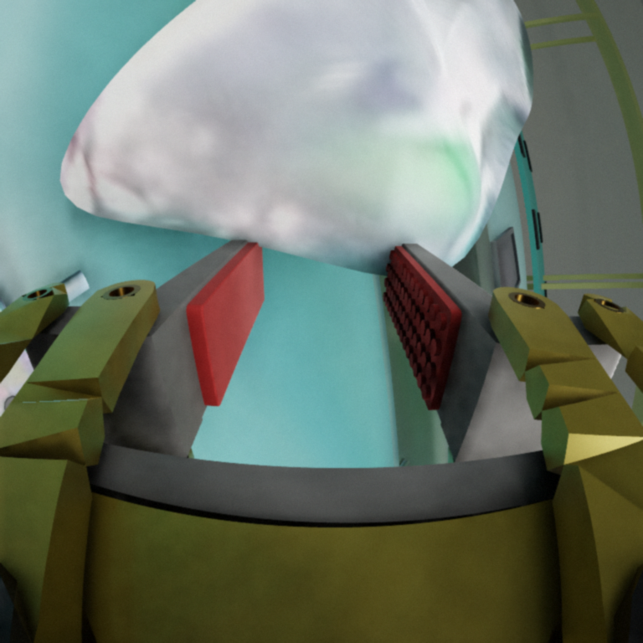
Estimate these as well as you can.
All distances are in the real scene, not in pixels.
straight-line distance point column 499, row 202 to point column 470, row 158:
924mm
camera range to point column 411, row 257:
83mm
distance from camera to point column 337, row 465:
250mm
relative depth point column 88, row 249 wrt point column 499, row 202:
-705mm
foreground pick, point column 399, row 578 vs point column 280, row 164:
point column 399, row 578
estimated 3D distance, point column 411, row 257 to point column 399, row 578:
77mm
